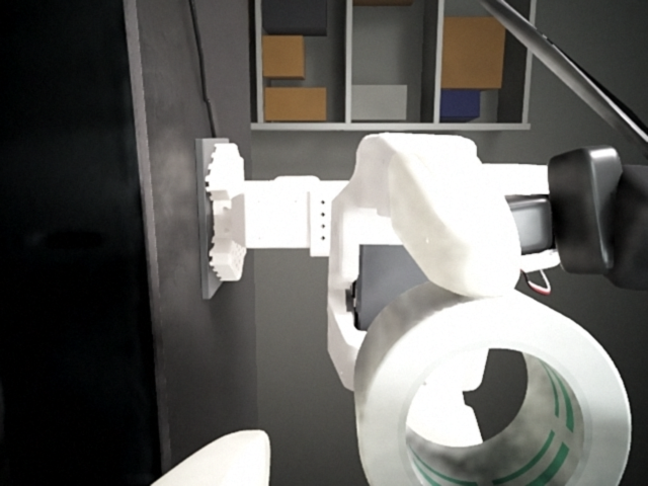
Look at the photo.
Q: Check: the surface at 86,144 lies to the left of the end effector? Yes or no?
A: yes
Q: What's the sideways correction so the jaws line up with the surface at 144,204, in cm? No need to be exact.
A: For the surface at 144,204: 5 cm to the left.
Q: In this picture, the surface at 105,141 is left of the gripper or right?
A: Left!
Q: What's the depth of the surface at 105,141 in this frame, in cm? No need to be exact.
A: Its depth is about 14 cm.
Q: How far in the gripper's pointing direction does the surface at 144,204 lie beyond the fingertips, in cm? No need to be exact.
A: 6 cm or so.
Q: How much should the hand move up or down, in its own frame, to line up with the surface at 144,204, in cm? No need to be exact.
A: 4 cm up in the tool frame.
